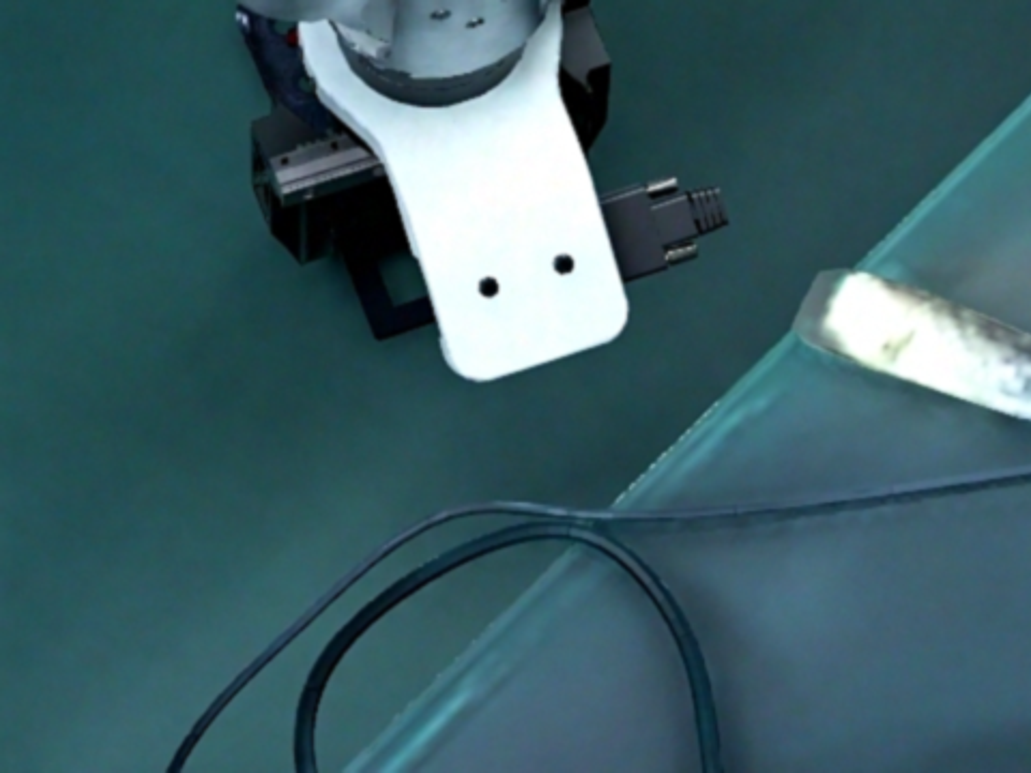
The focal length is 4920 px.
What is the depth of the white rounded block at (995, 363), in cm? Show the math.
True size ~ 1.9 cm
Edges: (982, 405), (1008, 326)
Size in the image = sqrt((1008 - 982)**2 + (405 - 326)**2) = 83 px
Depth = focal length * true size / size in the image = 4920 * 1.9 / 83 = 112.6 cm
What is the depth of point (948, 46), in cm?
140.3
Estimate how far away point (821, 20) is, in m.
1.405
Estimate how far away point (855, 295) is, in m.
1.115
